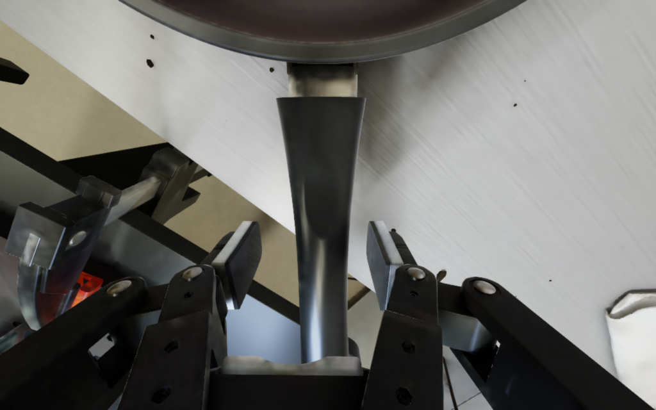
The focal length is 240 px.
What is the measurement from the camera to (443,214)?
183 mm

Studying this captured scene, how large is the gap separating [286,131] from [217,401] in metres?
0.096

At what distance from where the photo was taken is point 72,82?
966 mm

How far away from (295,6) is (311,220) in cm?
12.1

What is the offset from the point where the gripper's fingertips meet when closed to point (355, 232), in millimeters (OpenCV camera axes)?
(30, 7, 66)

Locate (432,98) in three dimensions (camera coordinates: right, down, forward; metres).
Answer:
(0.068, -0.069, 0.154)

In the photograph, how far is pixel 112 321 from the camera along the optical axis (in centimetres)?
6.1

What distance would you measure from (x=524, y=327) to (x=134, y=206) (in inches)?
7.57

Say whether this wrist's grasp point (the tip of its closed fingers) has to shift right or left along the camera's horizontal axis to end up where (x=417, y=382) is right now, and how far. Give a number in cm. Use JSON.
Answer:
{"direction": "right", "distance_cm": 2.3}

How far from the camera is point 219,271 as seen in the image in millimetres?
83

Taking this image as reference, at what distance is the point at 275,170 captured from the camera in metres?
0.171

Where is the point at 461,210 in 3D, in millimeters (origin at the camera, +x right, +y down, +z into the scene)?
(103, 4, 182)

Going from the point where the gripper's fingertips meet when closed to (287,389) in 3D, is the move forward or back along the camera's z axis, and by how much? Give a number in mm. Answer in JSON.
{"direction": "back", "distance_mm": 78}

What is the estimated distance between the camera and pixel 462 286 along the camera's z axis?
69 millimetres

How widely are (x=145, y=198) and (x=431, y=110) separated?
0.197 m

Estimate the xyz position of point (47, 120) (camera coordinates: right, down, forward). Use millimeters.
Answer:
(-1212, -367, 1018)

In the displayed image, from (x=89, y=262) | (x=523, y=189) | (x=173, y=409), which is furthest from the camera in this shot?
(x=523, y=189)

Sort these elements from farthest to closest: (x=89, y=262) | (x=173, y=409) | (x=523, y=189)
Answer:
(x=523, y=189)
(x=89, y=262)
(x=173, y=409)

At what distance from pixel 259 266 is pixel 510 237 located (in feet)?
4.118

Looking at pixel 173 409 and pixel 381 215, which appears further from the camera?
pixel 381 215

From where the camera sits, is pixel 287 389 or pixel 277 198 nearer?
pixel 287 389

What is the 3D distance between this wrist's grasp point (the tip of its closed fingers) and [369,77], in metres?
0.105

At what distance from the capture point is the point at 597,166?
0.557ft

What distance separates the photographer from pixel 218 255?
0.282ft

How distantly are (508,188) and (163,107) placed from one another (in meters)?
0.250

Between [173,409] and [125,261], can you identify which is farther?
[125,261]

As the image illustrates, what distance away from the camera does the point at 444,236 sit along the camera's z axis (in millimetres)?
190
